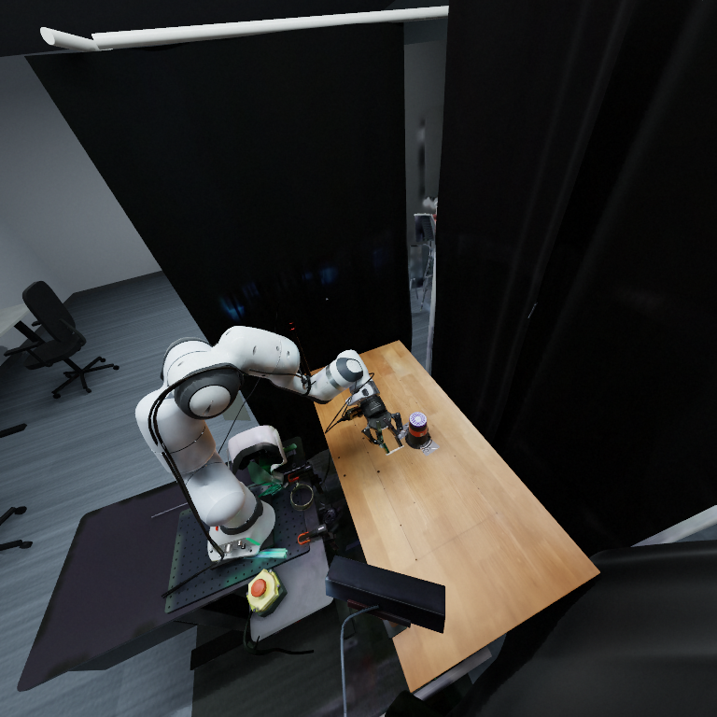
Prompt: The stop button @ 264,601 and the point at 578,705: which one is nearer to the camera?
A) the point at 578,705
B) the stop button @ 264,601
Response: A) the point at 578,705

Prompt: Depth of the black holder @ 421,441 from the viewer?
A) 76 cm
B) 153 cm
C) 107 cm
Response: C) 107 cm

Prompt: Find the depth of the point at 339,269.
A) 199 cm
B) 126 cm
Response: B) 126 cm

